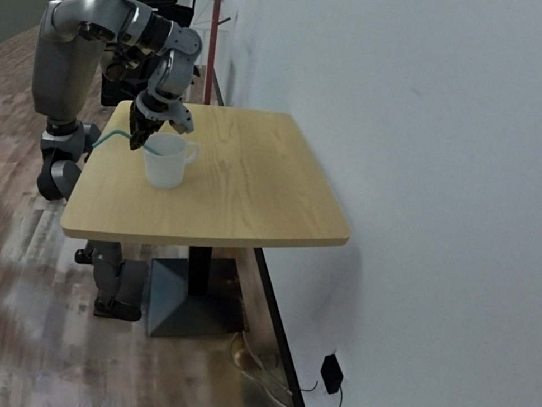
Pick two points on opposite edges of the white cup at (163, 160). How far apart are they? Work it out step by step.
True size ≈ 12.4 cm
Edge pixels: (149, 183), (180, 135)
Size in the image = √((180 − 149)² + (183 − 135)²) = 57 px
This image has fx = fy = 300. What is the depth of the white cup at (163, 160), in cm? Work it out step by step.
Distance from the camera = focal length × true size ÷ size in the image = 300 × 12.4 ÷ 57 = 65.3 cm
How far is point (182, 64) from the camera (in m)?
0.433
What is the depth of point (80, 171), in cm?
72.3
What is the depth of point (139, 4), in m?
0.364
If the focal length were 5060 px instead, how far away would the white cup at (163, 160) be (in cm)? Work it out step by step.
Distance from the camera = focal length × true size ÷ size in the image = 5060 × 12.4 ÷ 57 = 1100.8 cm
